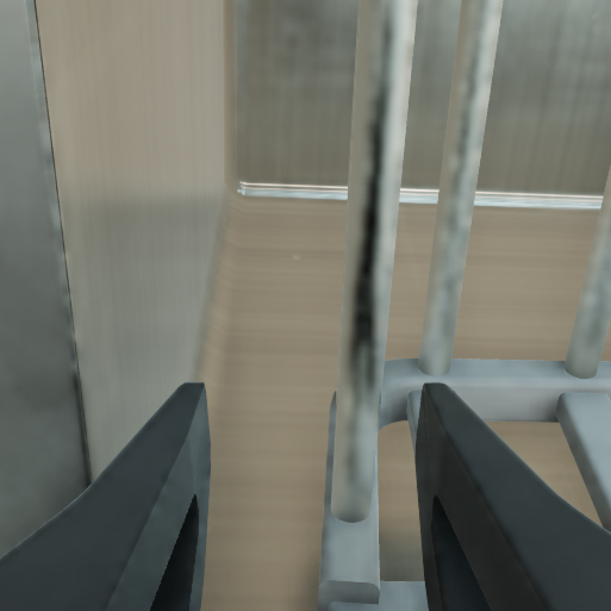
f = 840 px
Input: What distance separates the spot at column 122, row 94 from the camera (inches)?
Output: Close to 4.2 in.
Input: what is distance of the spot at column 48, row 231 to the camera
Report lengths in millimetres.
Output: That's 80 mm.
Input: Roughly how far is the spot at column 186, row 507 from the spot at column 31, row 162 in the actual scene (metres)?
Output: That's roughly 0.041 m.
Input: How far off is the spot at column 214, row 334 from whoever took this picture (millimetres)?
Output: Somewhere near 224 mm.
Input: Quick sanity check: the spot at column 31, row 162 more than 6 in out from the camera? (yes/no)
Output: No.
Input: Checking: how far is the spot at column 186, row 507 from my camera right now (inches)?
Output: I'd estimate 3.6 in.
